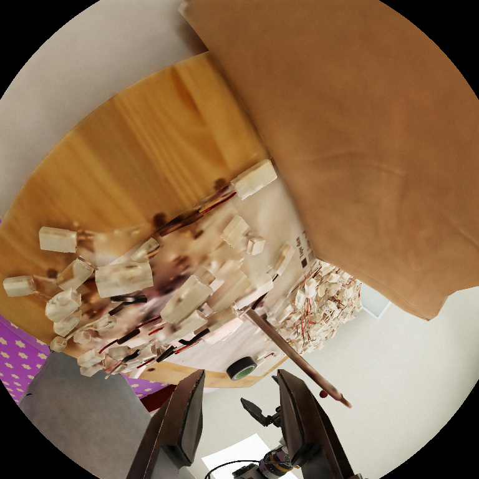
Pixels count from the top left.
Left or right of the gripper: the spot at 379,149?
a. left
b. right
b. right
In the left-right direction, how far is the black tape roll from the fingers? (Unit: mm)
10 mm left.
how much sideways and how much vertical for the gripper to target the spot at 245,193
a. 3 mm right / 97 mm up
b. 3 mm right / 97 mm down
a. 3 mm right / 97 mm up
